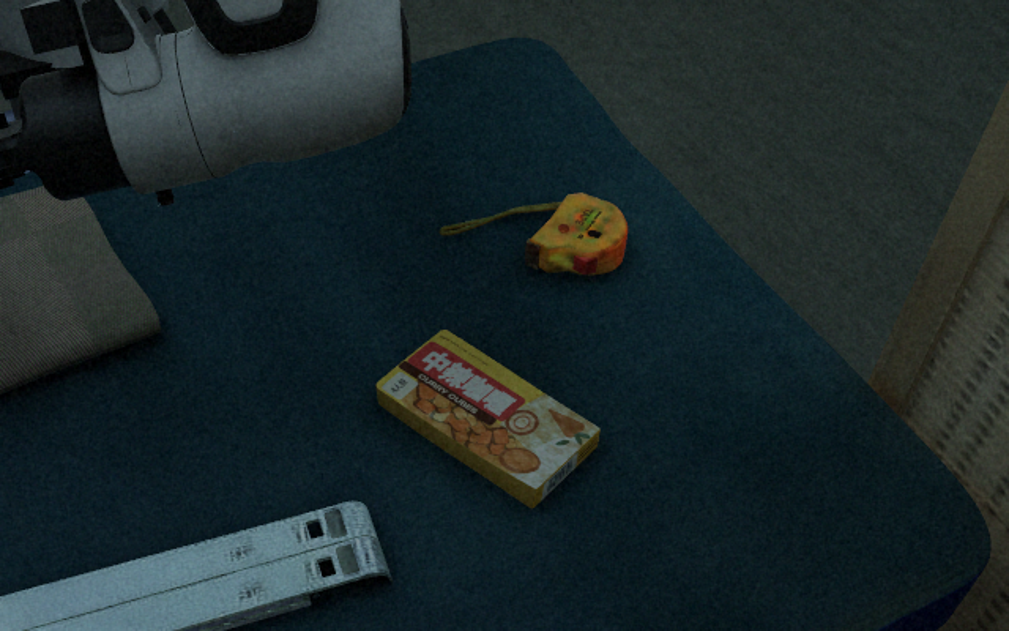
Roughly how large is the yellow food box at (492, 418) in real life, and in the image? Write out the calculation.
Real size ~ 15.6 cm
Opposite edges: (403, 359), (570, 471)
Size in the image = sqrt((570 - 403)**2 + (471 - 359)**2) = 201 px
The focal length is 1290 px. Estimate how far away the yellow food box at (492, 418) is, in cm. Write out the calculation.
Depth = focal length * real size / size in the image = 1290 * 15.6 / 201 = 100.1 cm
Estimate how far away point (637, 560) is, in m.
0.894
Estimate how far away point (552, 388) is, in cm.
99.8
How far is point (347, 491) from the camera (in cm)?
92.2
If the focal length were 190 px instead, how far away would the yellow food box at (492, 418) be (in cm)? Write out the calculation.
Depth = focal length * real size / size in the image = 190 * 15.6 / 201 = 14.7 cm
